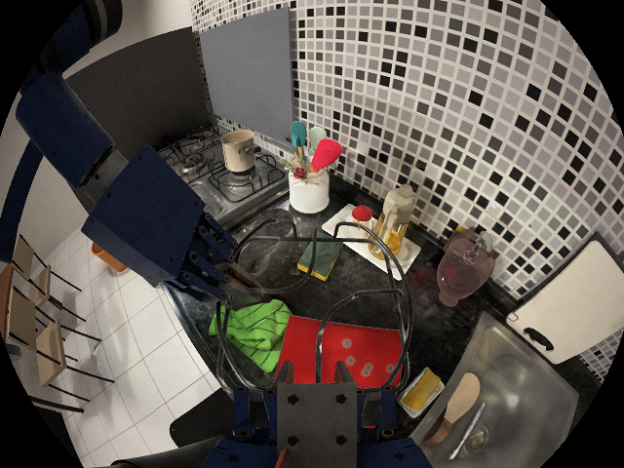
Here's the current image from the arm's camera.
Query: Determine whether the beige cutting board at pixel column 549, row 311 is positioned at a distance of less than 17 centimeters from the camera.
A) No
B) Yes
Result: A)
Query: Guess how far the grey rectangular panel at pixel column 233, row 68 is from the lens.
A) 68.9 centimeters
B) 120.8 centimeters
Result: A)
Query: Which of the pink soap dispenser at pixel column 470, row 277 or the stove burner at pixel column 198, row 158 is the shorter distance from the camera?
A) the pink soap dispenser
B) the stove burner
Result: A)
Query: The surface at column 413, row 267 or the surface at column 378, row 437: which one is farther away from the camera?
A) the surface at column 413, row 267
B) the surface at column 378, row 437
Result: A)
